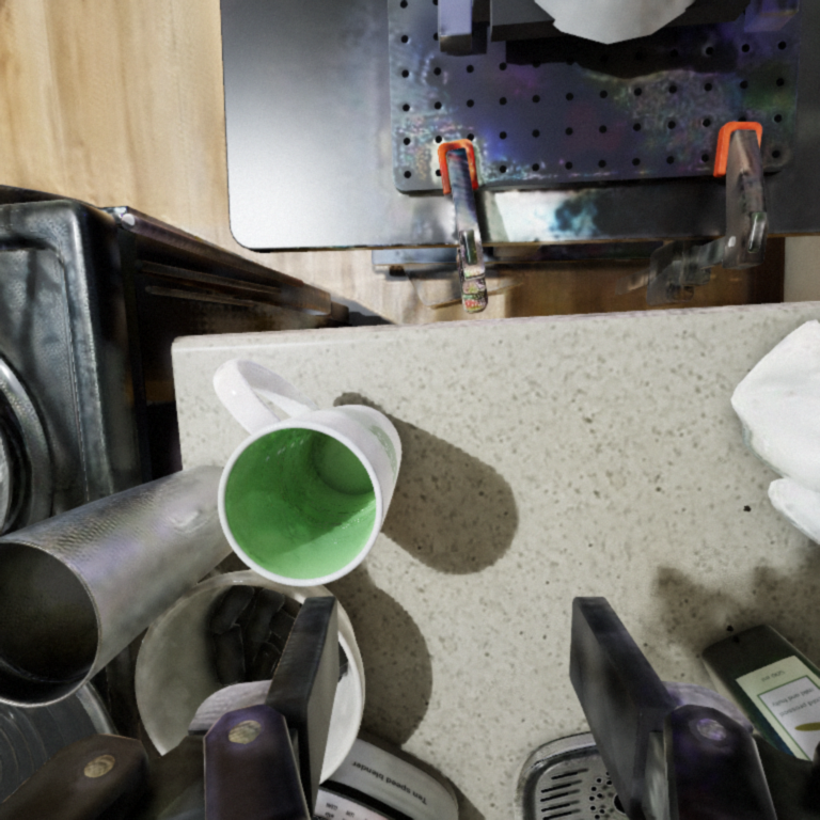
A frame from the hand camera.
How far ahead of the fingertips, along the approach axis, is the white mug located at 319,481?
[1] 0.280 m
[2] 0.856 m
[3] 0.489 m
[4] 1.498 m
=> [1]
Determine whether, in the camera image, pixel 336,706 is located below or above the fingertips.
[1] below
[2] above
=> [1]
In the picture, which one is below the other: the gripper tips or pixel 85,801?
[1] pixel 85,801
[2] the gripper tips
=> [1]
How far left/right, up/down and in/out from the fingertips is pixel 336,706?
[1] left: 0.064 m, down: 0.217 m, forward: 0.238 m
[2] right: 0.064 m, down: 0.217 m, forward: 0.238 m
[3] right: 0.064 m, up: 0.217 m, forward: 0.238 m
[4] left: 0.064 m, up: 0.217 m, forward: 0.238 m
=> [1]
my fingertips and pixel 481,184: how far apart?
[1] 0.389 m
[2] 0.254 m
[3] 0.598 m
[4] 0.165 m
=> [1]
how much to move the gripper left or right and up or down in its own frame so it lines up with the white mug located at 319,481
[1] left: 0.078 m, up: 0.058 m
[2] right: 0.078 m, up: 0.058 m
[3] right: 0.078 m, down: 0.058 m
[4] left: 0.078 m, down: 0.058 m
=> [4]
